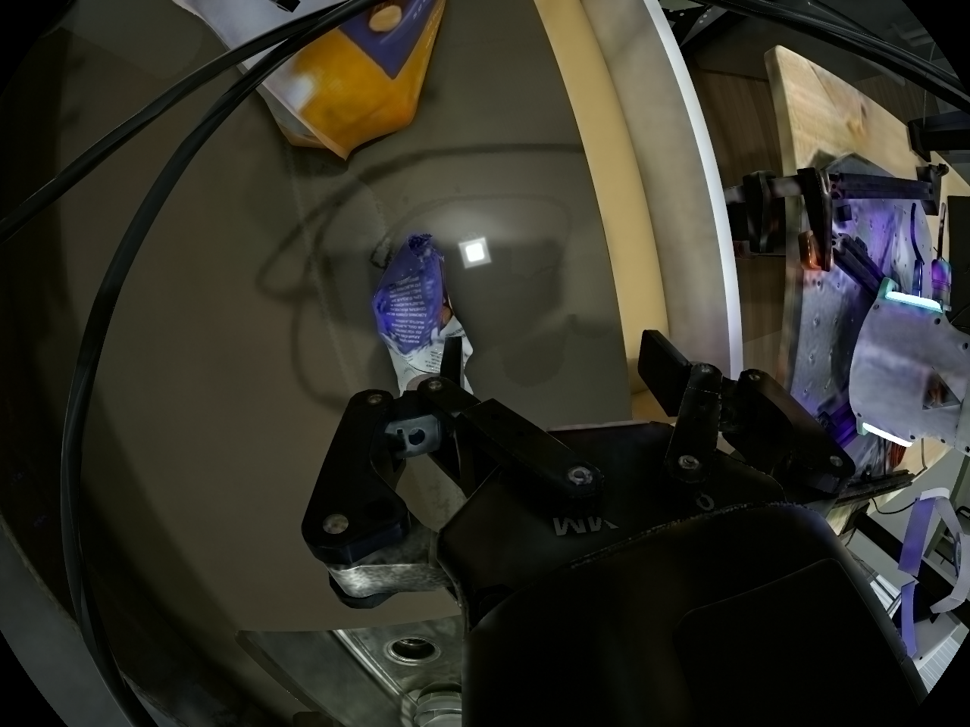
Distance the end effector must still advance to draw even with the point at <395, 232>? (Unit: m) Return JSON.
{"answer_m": 0.085}

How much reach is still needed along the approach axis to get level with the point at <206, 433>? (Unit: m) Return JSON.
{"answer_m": 0.042}

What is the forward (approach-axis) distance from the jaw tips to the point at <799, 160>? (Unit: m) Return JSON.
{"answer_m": 0.148}

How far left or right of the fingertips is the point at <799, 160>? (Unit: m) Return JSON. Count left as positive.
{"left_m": -0.287}

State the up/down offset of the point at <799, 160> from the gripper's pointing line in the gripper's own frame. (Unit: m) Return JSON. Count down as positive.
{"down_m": -0.133}

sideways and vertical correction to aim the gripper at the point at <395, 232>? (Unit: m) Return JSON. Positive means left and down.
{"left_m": 0.083, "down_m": -0.039}

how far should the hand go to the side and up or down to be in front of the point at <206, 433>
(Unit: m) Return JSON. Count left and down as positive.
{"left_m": 0.250, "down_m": 0.092}

